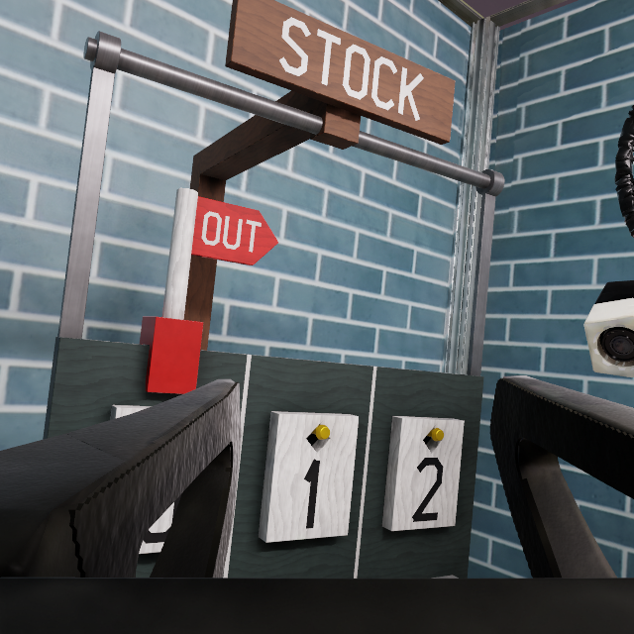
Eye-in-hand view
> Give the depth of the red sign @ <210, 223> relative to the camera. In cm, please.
30.9 centimetres, roughly.
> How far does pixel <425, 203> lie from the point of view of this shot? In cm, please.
The depth is 89.0 centimetres.
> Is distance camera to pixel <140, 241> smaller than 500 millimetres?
Nope
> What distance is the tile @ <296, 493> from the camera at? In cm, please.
I'd say 32.0 centimetres.
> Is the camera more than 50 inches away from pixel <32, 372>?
Nope
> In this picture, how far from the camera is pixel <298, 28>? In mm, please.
About 318 millimetres.
